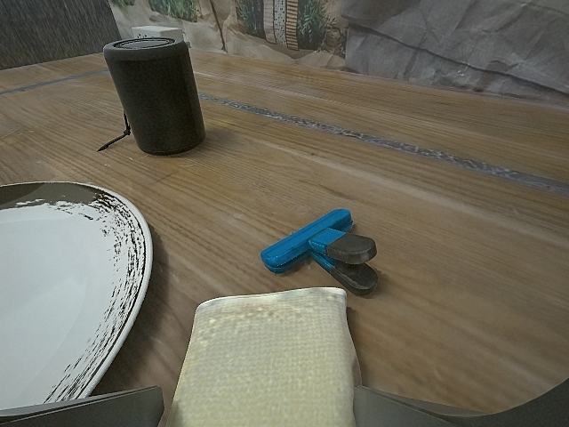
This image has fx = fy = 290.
distance from camera to point column 271, row 425, in inches? Just the number.
Answer:
4
distance from camera to the black speaker at column 156, row 69, in inches? Just the number.
Answer:
11
distance from camera to point column 297, row 176, in inches? Just the number.
Answer:
11
distance from camera to point column 505, row 273, in inches? Just the number.
Answer:
7
distance from camera to point column 124, row 423, in inches? Just the number.
Answer:
3
